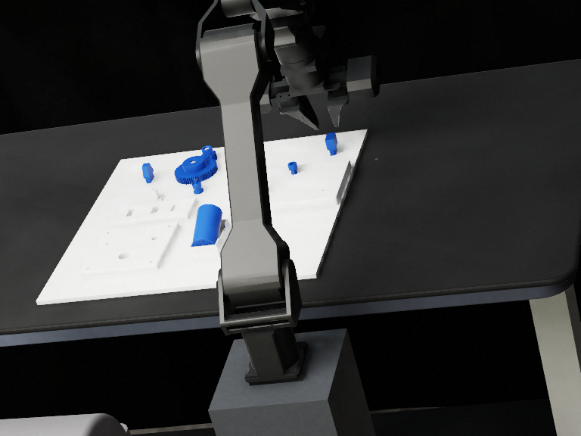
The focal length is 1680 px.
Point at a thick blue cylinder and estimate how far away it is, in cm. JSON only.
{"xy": [203, 225], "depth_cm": 217.6}
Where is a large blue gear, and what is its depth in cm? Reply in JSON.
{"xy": [203, 166], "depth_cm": 238.9}
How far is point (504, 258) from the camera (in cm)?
201.2
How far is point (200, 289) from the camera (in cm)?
212.5
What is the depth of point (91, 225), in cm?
234.0
